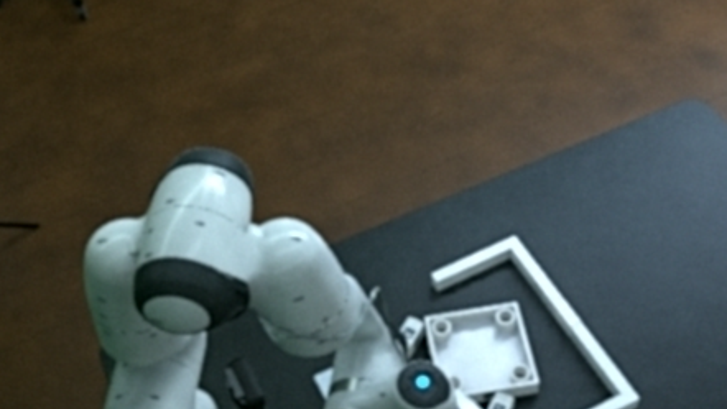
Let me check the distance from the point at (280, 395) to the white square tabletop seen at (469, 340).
34 centimeters.

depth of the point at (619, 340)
169 centimeters.

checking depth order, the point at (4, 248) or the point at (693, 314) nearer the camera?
The point at (693, 314).

